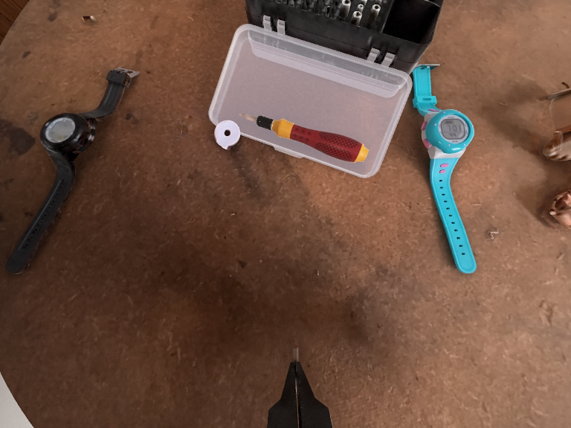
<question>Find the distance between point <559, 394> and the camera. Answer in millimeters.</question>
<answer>Roughly 135 millimeters.</answer>
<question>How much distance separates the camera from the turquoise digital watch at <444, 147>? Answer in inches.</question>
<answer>Roughly 5.8 inches.</answer>
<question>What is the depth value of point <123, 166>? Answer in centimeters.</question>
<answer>Roughly 16.8 centimeters.</answer>
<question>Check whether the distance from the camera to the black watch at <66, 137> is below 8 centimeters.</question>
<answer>Nope.</answer>
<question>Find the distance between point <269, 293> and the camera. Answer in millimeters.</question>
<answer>Roughly 148 millimeters.</answer>
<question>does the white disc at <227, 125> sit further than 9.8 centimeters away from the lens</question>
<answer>Yep.</answer>
